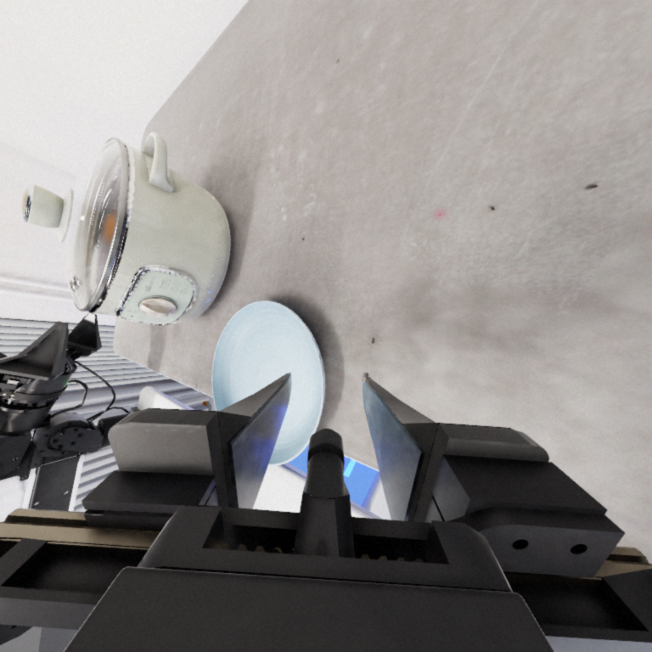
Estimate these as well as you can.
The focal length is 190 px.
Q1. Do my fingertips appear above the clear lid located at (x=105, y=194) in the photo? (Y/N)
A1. N

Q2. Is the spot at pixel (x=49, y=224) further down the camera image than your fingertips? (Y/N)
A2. N

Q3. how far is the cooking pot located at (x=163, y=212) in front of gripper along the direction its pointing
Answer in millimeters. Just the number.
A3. 141

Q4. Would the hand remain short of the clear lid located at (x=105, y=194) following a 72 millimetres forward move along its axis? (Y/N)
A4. Y

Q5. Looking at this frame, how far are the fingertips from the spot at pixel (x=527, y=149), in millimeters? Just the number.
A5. 235

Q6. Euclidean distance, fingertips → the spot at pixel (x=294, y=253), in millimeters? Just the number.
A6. 194

